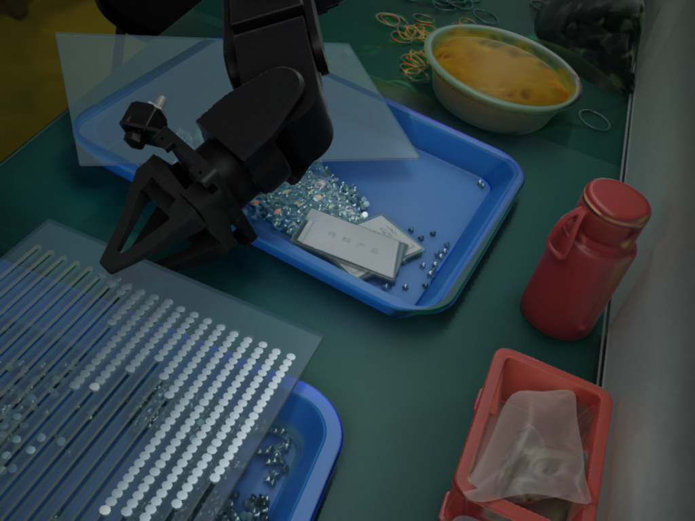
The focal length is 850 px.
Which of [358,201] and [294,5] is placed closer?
[294,5]

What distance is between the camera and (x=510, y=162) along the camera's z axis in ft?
3.000

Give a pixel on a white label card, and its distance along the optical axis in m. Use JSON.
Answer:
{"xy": [332, 243], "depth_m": 0.774}

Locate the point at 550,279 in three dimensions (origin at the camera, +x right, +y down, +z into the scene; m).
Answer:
(0.177, 0.016, 0.739)

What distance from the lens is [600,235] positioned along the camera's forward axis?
2.280 ft

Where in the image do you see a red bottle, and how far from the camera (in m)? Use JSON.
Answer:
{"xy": [570, 305], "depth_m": 0.737}

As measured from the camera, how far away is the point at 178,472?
0.495 m

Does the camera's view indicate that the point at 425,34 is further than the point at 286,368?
Yes

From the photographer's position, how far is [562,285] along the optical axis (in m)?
0.731

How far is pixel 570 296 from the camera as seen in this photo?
73.2 cm

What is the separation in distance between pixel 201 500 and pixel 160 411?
7.7 cm

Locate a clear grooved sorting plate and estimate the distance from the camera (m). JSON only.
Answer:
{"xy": [219, 365], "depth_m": 0.567}

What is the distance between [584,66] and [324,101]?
65.6cm

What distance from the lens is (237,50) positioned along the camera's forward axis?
661 mm

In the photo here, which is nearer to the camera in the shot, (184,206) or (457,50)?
(184,206)

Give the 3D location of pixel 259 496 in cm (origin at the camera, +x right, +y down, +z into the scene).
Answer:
(-6.0, 16.0, 57.5)

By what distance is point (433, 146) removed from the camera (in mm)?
939

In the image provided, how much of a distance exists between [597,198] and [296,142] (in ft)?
0.823

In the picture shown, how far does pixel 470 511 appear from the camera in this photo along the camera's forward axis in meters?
0.582

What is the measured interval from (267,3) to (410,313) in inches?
11.09

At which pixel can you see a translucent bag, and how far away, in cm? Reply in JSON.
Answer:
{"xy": [533, 464], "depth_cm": 59.2}
